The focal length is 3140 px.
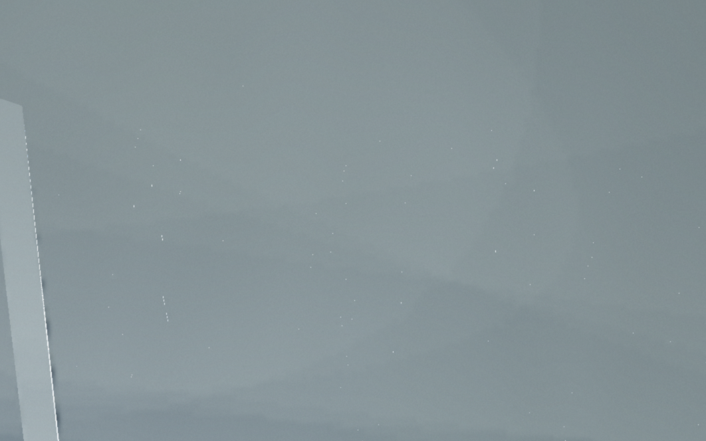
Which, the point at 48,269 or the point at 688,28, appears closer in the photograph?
the point at 688,28

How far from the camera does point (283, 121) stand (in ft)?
13.34

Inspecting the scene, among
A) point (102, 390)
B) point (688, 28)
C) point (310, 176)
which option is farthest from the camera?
point (102, 390)

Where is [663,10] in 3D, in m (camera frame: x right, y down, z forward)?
(0.380, -0.256, 3.828)

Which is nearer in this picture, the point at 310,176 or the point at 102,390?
the point at 310,176

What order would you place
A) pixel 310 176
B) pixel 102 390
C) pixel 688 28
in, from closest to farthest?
pixel 688 28 → pixel 310 176 → pixel 102 390

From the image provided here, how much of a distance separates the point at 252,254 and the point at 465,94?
428 millimetres

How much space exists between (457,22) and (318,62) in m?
0.20

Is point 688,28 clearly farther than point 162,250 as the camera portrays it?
No

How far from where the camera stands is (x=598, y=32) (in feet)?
12.70

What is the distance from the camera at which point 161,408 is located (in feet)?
14.64

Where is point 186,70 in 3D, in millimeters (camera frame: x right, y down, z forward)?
(-215, -193, 4044)

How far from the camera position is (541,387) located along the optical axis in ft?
14.06

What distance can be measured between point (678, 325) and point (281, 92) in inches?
24.34

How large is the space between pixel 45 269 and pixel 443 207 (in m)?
0.59

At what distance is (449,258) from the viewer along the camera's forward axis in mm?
4165

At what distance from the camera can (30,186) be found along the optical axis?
13.880 feet

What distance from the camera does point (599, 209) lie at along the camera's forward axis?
4056 millimetres

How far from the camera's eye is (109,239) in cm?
426.7

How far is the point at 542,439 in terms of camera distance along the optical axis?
4349mm

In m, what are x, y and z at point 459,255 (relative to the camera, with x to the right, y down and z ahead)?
(0.141, 0.046, 4.157)

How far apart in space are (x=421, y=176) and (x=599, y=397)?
433 mm

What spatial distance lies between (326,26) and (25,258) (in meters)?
0.63
